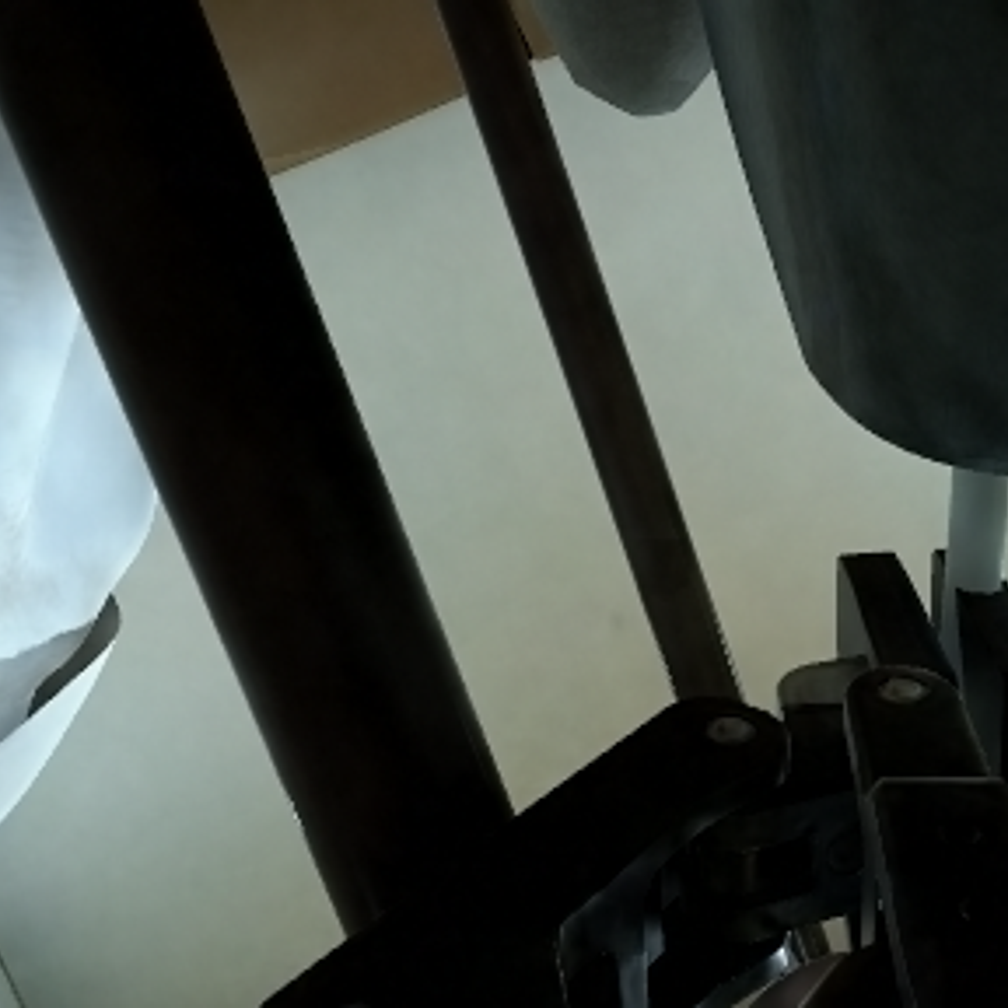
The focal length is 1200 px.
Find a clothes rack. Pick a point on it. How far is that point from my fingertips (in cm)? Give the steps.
Where the fingertips would meet: at (909, 620), depth: about 16.8 cm
Clothes rack: at (397, 743), depth: about 10.7 cm
Ahead = object depth - fingertip depth = 10.7 - 16.8 = -6.1 cm
Right of the fingertips: about -5.9 cm
Down from the fingertips: about 0.5 cm
Straight-line distance = sqrt(ahead^2 + right^2 + down^2) = sqrt((-6.1)^2 + (-5.9)^2 + 0.5^2) = 8.5 cm
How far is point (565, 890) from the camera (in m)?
0.095
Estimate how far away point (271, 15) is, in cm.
172.0
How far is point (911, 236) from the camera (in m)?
0.092
